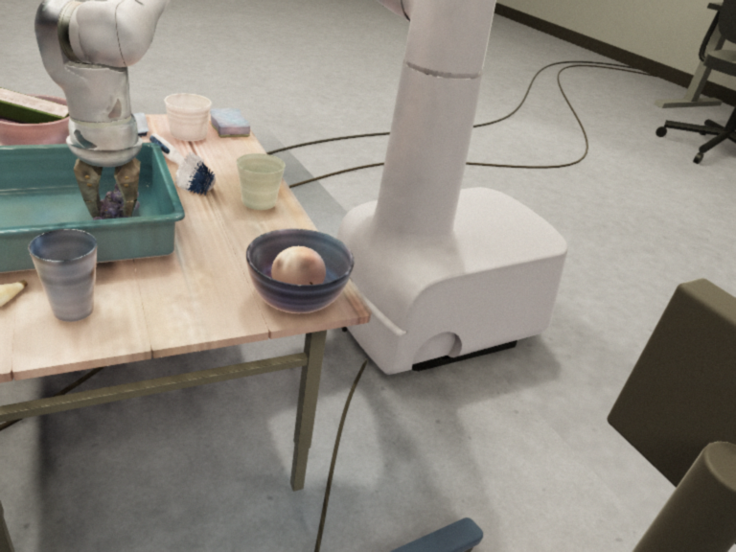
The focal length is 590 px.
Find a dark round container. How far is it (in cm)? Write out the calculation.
Location: (280, 241)
Opposite edges: (248, 270), (352, 270)
Apparent size = 352 - 248 = 104 px
Real size ≈ 13.7 cm
Distance = focal length × real size / apparent size = 590 × 13.7 / 104 = 77.7 cm
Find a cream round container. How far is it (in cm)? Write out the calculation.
Location: (196, 114)
Opposite edges: (167, 116), (208, 116)
Apparent size = 208 - 167 = 41 px
Real size ≈ 8.2 cm
Distance = focal length × real size / apparent size = 590 × 8.2 / 41 = 118.0 cm
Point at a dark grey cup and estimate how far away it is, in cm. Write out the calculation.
Location: (59, 276)
Opposite edges: (62, 229), (62, 321)
Apparent size = 321 - 229 = 92 px
Real size ≈ 11.4 cm
Distance = focal length × real size / apparent size = 590 × 11.4 / 92 = 73.1 cm
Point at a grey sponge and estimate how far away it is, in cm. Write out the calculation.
Location: (222, 117)
Opposite edges: (210, 123), (248, 123)
Apparent size = 248 - 210 = 38 px
Real size ≈ 8.6 cm
Distance = focal length × real size / apparent size = 590 × 8.6 / 38 = 133.5 cm
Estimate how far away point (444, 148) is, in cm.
115.3
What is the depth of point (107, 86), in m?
0.789
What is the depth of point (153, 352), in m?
0.725
